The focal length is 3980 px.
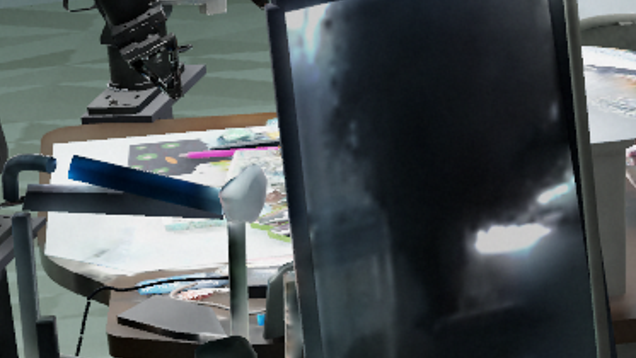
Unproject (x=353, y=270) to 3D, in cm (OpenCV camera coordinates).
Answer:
(3.4, 8.7, 381.4)

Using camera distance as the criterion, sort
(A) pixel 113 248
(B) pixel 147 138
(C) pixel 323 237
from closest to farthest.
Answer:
1. (C) pixel 323 237
2. (A) pixel 113 248
3. (B) pixel 147 138

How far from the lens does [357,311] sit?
3826 millimetres

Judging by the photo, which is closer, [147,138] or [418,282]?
[418,282]

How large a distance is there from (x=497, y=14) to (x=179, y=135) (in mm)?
1154

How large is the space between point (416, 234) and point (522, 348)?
0.170 metres

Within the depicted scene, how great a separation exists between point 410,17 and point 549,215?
0.849 feet

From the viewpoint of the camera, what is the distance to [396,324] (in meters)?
3.849

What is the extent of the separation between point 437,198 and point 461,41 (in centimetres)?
15.5

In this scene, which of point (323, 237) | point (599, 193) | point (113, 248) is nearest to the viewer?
point (323, 237)

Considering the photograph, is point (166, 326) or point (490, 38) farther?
point (166, 326)

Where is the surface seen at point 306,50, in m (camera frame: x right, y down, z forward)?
(-0.011, -0.121, 3.735)

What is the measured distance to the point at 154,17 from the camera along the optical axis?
4.570m

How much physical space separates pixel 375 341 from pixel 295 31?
327 mm

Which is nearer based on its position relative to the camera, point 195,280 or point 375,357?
point 375,357

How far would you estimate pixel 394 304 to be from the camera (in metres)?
3.842

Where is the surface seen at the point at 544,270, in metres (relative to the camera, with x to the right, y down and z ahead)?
(0.222, 0.089, 3.895)

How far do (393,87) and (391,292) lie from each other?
0.203 meters

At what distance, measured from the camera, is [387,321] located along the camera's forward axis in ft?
12.611

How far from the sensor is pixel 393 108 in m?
3.789

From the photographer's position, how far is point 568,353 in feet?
12.877

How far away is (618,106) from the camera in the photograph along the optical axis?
4.090 meters

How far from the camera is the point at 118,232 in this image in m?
4.554
